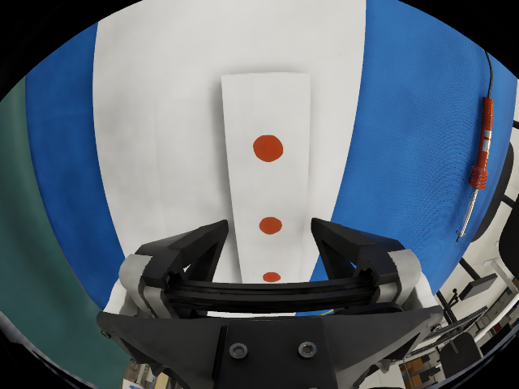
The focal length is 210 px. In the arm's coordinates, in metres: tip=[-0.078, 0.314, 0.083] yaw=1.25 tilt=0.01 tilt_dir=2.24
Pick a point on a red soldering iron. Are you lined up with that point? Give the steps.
Red soldering iron: at (481, 161)
Where the gripper would land: (269, 213)
Error right in the picture ≈ 0.257 m
Error up in the picture ≈ 0.055 m
Picture right, in the arm's axes = (cos(yaw), sin(yaw)) = (cos(1.25), sin(1.25)) = (0.315, 0.949)
Picture up, in the arm's axes = (-sin(yaw), cos(yaw)) = (-0.949, 0.315)
Move = error right × picture right + error up × picture up = 0.257 × (0.315, 0.949) + 0.055 × (-0.949, 0.315) = (0.029, 0.261) m
Target = tip + move = (-0.078, 0.314) + (0.029, 0.261) = (-0.049, 0.575) m
Length of the move = √(0.029² + 0.261²) = 0.263 m
Lined up (within 0.02 m)? 0.263 ≥ 0.02, so no
